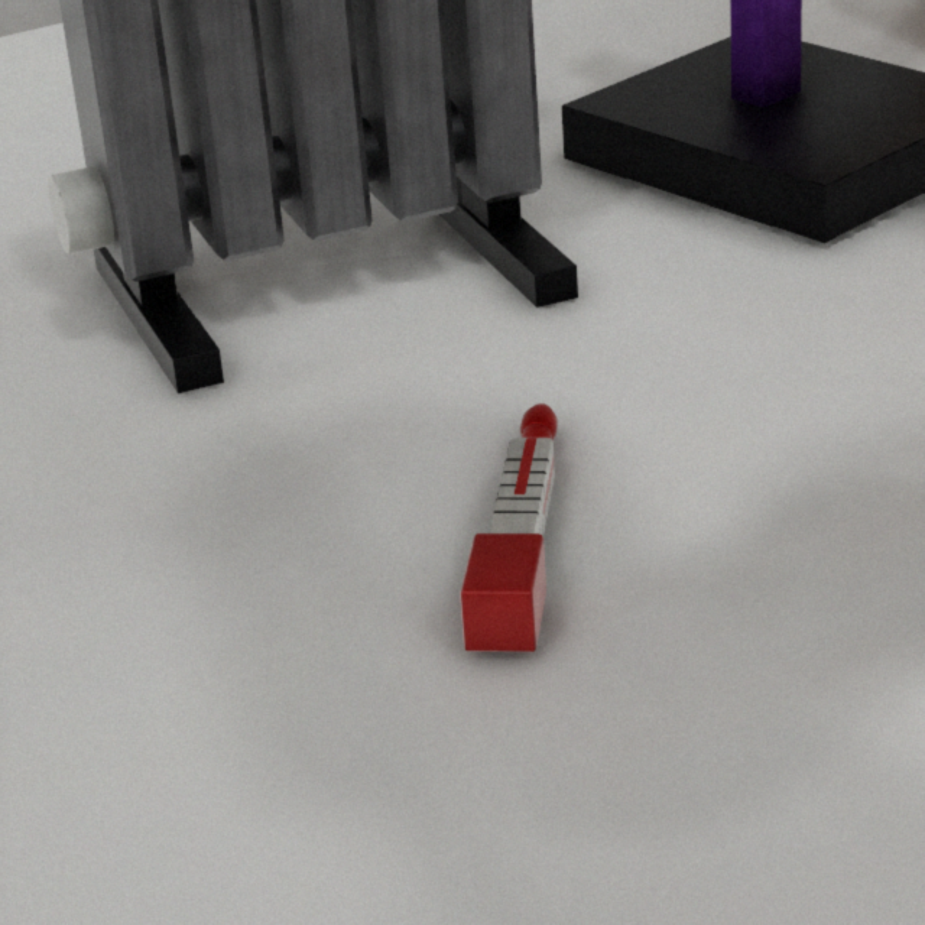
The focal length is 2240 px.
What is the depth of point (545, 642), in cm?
37.2
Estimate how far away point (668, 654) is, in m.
0.37
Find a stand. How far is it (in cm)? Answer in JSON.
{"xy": [811, 172], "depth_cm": 49.8}
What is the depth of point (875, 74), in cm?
54.9
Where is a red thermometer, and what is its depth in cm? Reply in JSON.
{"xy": [516, 590], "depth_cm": 36.2}
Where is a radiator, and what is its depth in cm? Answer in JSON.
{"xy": [321, 83], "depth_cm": 46.3}
